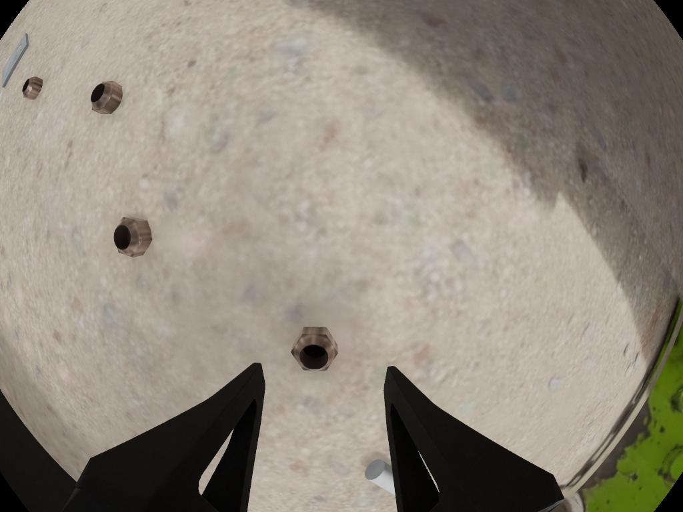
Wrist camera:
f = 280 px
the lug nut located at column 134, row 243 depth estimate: 11.2 centimetres
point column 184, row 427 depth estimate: 5.0 centimetres
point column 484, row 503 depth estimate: 3.0 centimetres
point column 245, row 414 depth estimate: 8.6 centimetres
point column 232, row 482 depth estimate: 6.6 centimetres
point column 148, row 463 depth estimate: 3.4 centimetres
